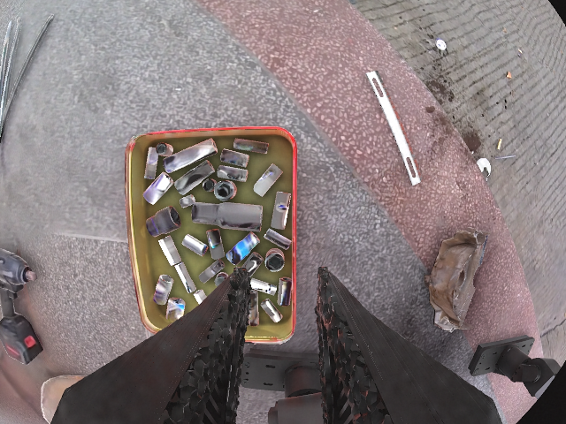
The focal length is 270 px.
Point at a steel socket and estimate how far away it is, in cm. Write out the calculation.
Position in the image: (169, 245)
Edge pixels: (163, 237), (176, 263)
Apparent size = √((176 − 163)² + (263 − 237)²) = 29 px
True size ≈ 4.0 cm
Distance from the camera = focal length × true size ÷ apparent size = 270 × 4.0 ÷ 29 = 37.2 cm
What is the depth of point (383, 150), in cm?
36.3
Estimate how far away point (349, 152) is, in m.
0.364
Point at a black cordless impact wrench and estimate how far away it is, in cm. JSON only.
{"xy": [14, 267], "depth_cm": 33.0}
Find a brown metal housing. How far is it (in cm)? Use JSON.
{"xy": [461, 260], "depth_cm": 32.5}
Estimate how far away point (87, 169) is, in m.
0.360
